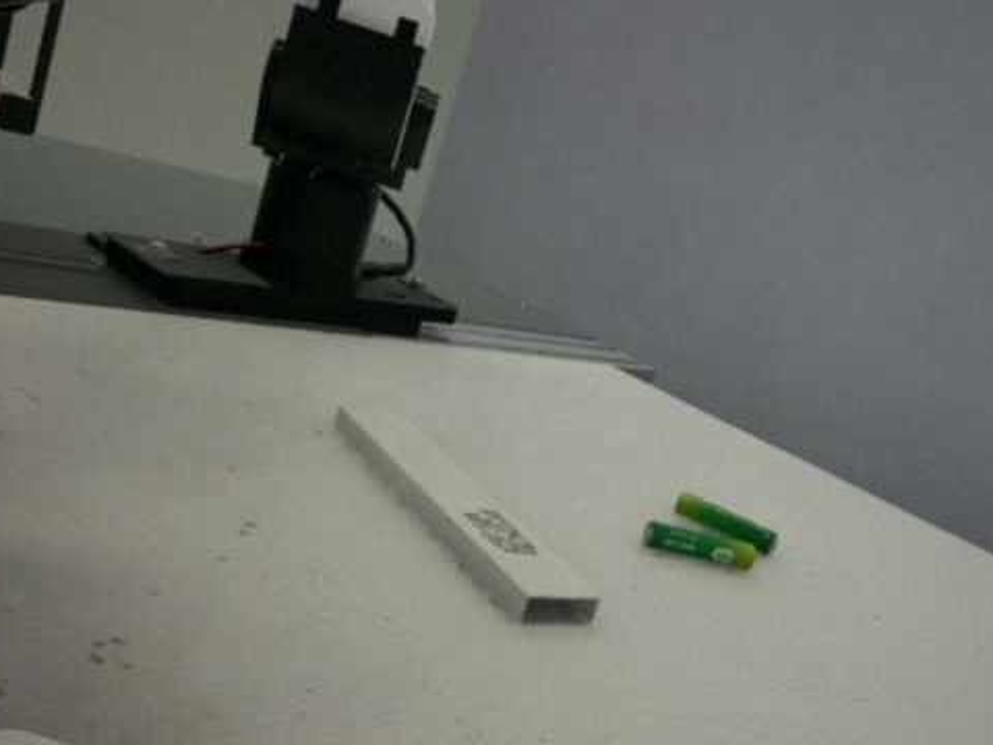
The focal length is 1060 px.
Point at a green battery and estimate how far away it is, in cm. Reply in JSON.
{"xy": [685, 545], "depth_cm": 39.4}
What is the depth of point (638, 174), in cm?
82.7
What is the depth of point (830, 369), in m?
0.708
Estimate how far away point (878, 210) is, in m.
0.693
